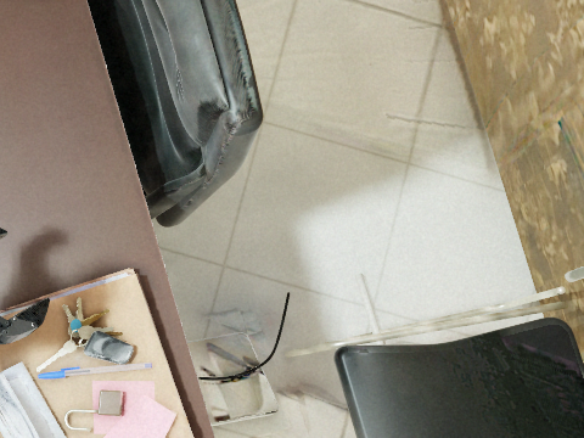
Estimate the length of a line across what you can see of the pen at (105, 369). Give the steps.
Actual span ~ 11.7 cm
Endpoints: (64, 373), (151, 365)
Apparent span = sqrt((151 - 64)**2 + (373 - 365)**2) = 87 px
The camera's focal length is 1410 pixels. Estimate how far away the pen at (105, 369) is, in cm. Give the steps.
Distance from the camera = focal length * actual span / apparent span = 1410 * 11.7 / 87 = 189.6 cm
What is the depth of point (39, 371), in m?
1.88
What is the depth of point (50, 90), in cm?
199.5
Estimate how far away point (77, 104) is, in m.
2.00
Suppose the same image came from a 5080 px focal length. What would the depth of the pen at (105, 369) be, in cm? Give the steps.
Distance from the camera = focal length * actual span / apparent span = 5080 * 11.7 / 87 = 683.2 cm
